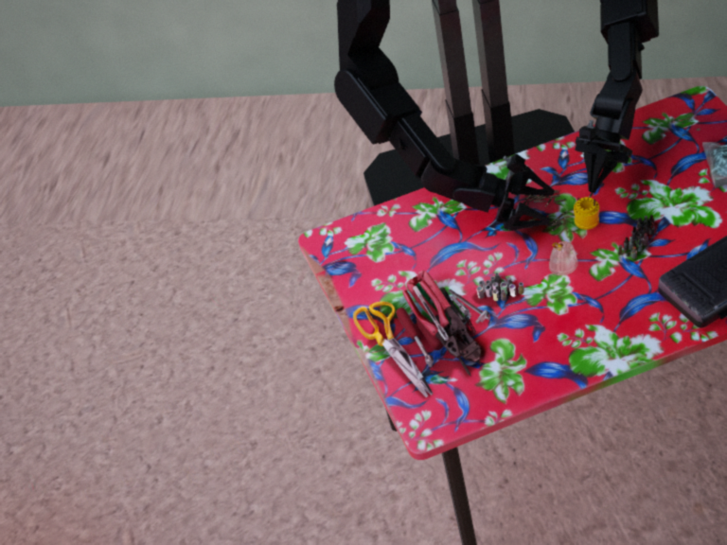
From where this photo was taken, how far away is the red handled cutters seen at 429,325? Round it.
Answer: 2.0 m
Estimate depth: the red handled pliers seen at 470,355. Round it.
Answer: 2.0 m
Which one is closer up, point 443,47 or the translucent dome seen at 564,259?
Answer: the translucent dome seen at 564,259
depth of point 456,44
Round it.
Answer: 2.5 m
